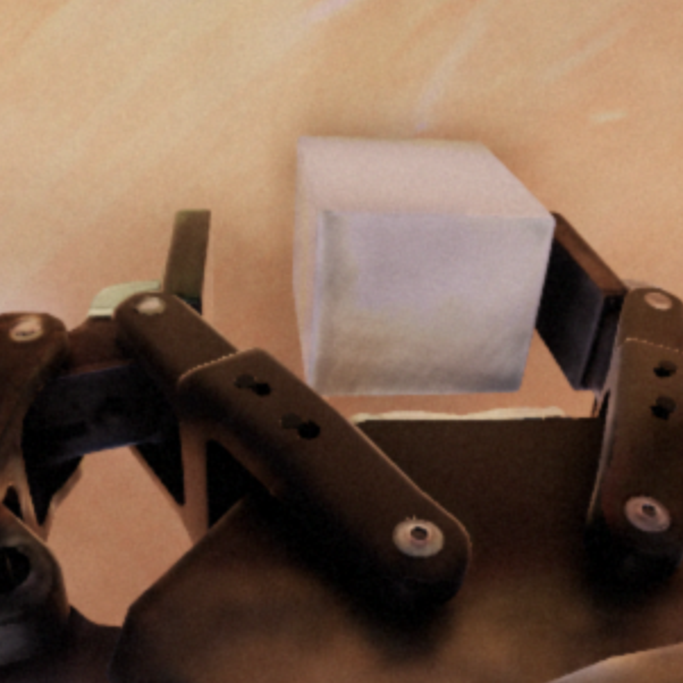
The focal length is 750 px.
Query: how far away is the white block at pixel column 439, row 280 from the camera in this shot
Report lengths in cm.
Result: About 13.8 centimeters.
Query: Is the surface at column 484, row 30 farther from the camera than the surface at column 527, row 429, or is it the other way around?
Result: The surface at column 484, row 30 sits farther back.
Query: The surface at column 389, row 327 — depth? Report lengths in cm.
Result: Its depth is about 14.2 centimeters.
Query: Is the gap between the camera and the surface at column 7, row 157 smaller than 10 centimeters?
Result: No.
Query: How far apart are the white block at pixel column 439, row 280 and the surface at column 150, row 470 in real space, point to point? Report lengths in cm.
Result: That's roughly 6.3 centimeters.
Query: Between the surface at column 157, row 262 and the surface at column 652, row 582, which is at greater depth?
Result: It would be the surface at column 157, row 262.
Query: Would the surface at column 150, row 470 be more than 7.2 centimeters from the camera in this shot?
Result: Yes.
Query: Estimate the true distance between the surface at column 527, row 429 and the surface at column 389, row 327. Report lengths in cm.
Result: Estimated: 5.2 centimeters.
